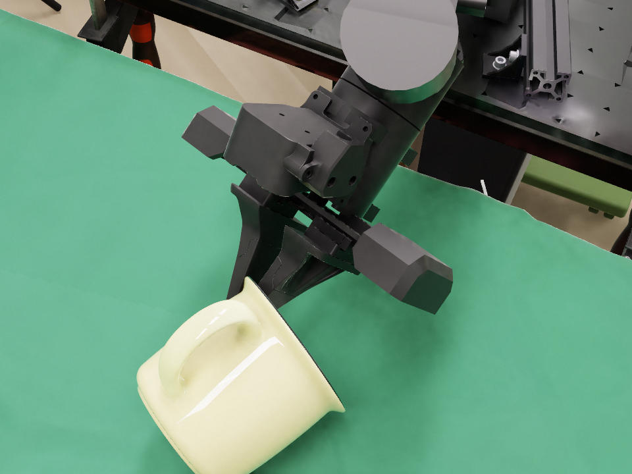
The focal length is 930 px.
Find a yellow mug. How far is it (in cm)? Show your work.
Position in the image: (254, 369)
Edges: (166, 437), (300, 340)
Apparent size = √((300 - 166)² + (437 - 340)²) = 165 px
Real size ≈ 8.7 cm
Depth = focal length · real size / apparent size = 930 · 8.7 / 165 = 49.0 cm
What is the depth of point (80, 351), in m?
0.616
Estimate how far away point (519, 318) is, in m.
0.648
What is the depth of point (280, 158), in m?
0.478
